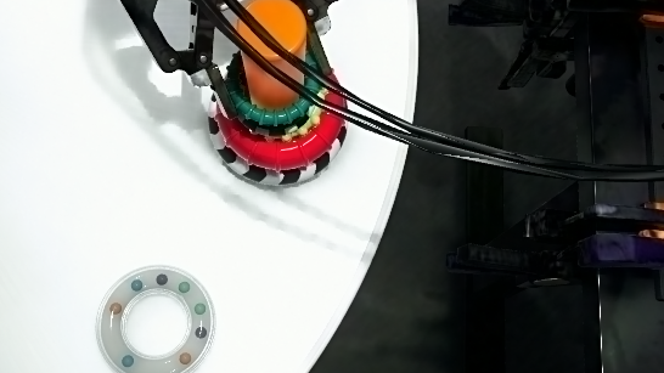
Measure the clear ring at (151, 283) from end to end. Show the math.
Actual span ≈ 8.3 cm
Opposite edges: (111, 368), (199, 280)
Apparent span = √((199 − 111)² + (368 − 280)²) = 124 px
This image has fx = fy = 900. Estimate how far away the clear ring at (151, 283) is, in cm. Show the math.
Distance = focal length × actual span ÷ apparent span = 900 × 8.3 ÷ 124 = 60.2 cm
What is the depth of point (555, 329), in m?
1.744
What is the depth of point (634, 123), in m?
0.748
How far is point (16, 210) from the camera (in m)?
0.663
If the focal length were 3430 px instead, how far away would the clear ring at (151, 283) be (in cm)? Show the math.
Distance = focal length × actual span ÷ apparent span = 3430 × 8.3 ÷ 124 = 229.6 cm
